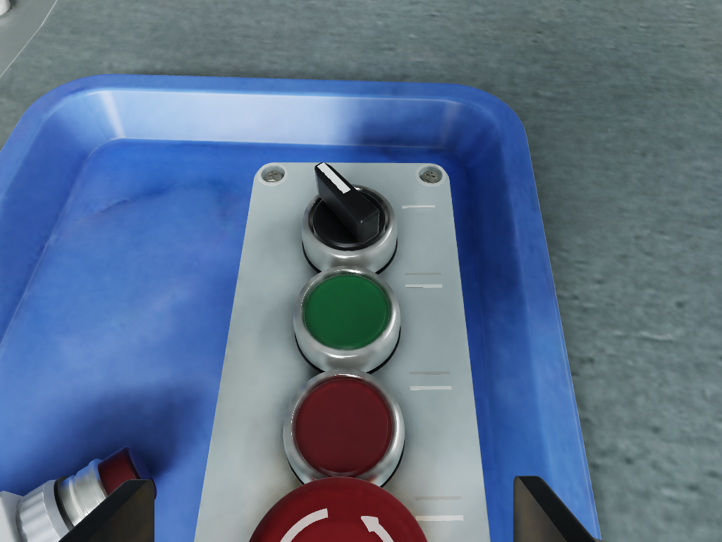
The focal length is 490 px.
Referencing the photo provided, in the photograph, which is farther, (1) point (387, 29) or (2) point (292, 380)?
(1) point (387, 29)

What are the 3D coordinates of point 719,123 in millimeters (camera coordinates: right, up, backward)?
(211, 87, -286)

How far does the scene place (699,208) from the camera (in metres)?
0.253

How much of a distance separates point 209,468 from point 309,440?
0.028 meters

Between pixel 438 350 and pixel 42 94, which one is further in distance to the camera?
pixel 42 94

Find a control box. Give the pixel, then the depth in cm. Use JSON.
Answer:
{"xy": [373, 274], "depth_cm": 13.4}

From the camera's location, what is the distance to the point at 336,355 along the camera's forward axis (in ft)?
0.399

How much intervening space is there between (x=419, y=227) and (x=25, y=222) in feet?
0.624

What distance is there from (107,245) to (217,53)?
159 millimetres

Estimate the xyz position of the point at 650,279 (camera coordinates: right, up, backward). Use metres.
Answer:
(0.137, -0.004, -0.230)

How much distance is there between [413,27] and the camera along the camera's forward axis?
1.107 ft

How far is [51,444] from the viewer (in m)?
0.187

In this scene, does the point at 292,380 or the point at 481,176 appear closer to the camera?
the point at 292,380

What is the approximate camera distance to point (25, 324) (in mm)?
214

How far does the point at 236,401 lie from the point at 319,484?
0.040 meters

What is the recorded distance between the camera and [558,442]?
0.535 ft

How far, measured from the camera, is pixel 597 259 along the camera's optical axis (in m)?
0.236

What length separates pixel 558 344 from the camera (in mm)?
182
